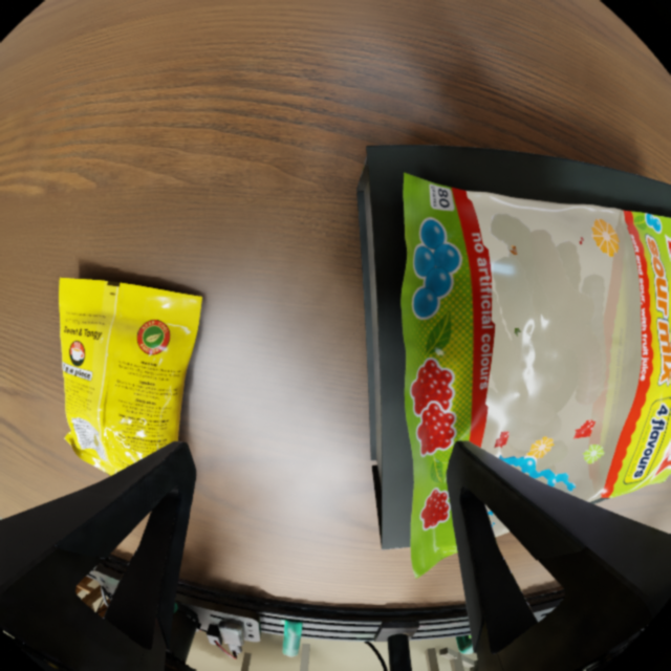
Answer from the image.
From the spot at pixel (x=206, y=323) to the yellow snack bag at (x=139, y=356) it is 5 centimeters.
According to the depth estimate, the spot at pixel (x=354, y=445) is 23 centimeters from the camera.
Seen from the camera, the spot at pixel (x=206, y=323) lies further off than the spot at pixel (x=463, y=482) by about 13 centimeters.
